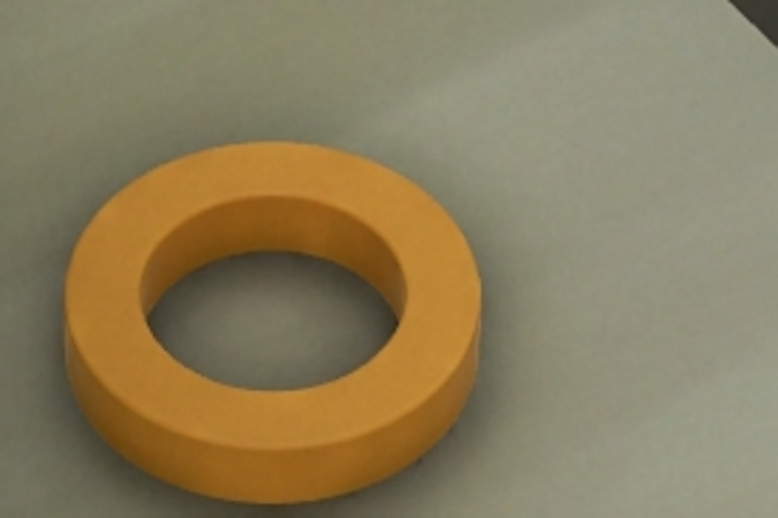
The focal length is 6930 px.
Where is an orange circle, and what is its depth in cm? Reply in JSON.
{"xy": [137, 239], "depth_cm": 71.0}
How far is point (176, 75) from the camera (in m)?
0.740
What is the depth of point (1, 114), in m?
0.734
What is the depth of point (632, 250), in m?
0.727
